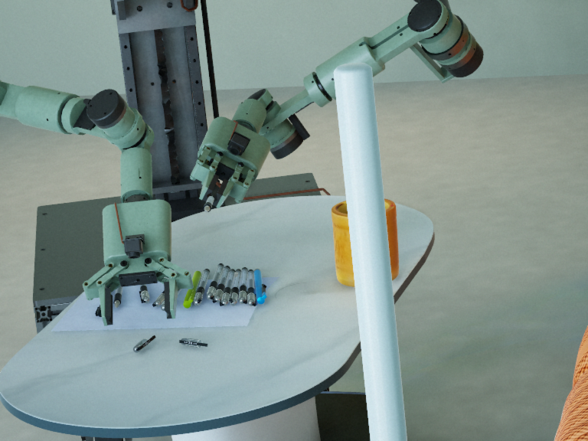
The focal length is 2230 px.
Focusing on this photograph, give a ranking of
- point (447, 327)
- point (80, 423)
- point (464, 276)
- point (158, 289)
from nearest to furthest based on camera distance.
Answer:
point (80, 423)
point (158, 289)
point (447, 327)
point (464, 276)

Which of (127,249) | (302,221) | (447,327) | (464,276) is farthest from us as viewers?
(464,276)

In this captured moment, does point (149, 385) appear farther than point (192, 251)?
No

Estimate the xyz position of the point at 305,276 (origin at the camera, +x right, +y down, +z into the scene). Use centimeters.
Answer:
(1.8, 8.5, 337.1)

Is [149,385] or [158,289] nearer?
[149,385]

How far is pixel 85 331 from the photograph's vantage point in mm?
3235

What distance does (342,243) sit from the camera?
3.286m

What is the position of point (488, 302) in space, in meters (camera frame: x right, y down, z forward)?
(0.399, 0.168, 4.581)

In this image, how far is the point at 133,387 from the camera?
9.843 ft

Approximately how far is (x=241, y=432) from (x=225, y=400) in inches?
10.91

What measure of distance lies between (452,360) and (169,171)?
666 mm

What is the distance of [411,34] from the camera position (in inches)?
136.58

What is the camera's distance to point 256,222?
3.667 meters

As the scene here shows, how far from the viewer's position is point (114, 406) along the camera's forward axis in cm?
293.7

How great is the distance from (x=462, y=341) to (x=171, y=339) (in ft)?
4.318

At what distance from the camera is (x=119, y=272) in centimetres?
316.7

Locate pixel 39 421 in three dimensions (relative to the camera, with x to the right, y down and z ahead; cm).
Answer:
(-33.5, 26.4, 292.9)

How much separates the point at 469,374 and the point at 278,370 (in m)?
1.258

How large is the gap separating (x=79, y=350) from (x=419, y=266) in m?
0.557

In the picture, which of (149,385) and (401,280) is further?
(401,280)

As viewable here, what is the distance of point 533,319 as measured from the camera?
4.453 m

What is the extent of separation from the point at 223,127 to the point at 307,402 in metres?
0.443

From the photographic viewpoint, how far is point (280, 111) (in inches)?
139.35
